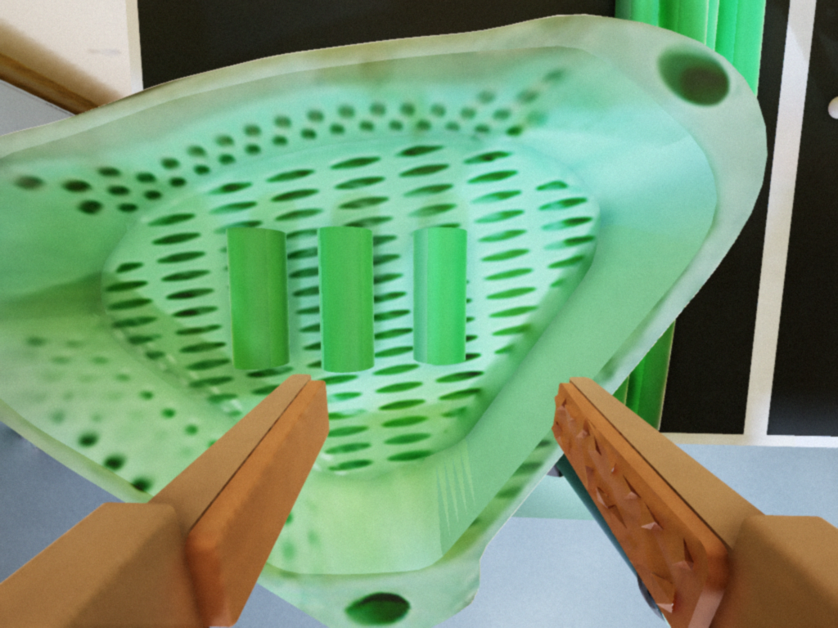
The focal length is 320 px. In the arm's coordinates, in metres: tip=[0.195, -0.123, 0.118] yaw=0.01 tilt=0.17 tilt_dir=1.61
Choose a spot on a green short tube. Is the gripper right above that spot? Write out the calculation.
Green short tube: pixel (267, 327)
Going straight down, the gripper lands at: (432, 332)
Offset right in the picture ≈ -0.091 m
Offset up in the picture ≈ 0.002 m
Picture right, in the arm's axes = (cos(yaw), sin(yaw)) = (cos(0.01), sin(0.01)) = (1.000, 0.010)
Picture up, in the arm's axes = (-sin(yaw), cos(yaw)) = (-0.010, 1.000)
Move = offset right × picture right + offset up × picture up = -0.091 × (1.000, 0.010) + 0.002 × (-0.010, 1.000) = (-0.091, 0.001) m
Goal = tip + move = (0.195, -0.123) + (-0.091, 0.001) = (0.104, -0.122) m
Distance to move = √((-0.091)² + 0.001²) = 0.091 m
Lined up (within 0.02 m)? 0.091 ≥ 0.02, so no
